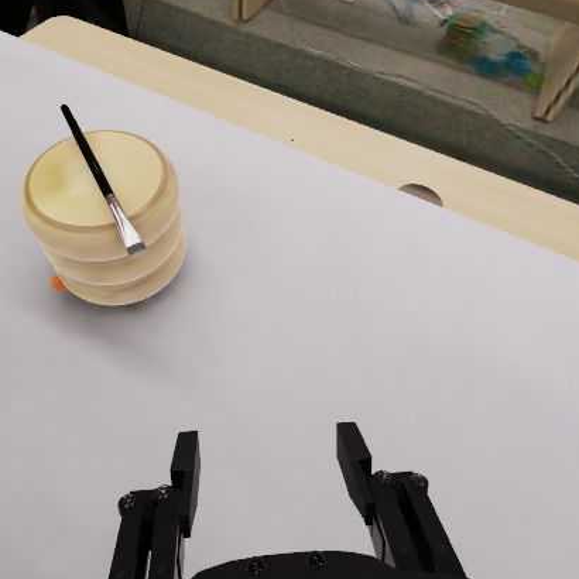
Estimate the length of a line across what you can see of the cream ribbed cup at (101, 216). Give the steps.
Actual size: about 12.6 cm
Edge pixels: (91, 131), (113, 304)
Size in pixels = sqrt((113 - 91)^2 + (304 - 131)^2) = 174 px
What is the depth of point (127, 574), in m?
0.11
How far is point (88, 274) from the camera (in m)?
0.30
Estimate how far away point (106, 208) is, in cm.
27.9
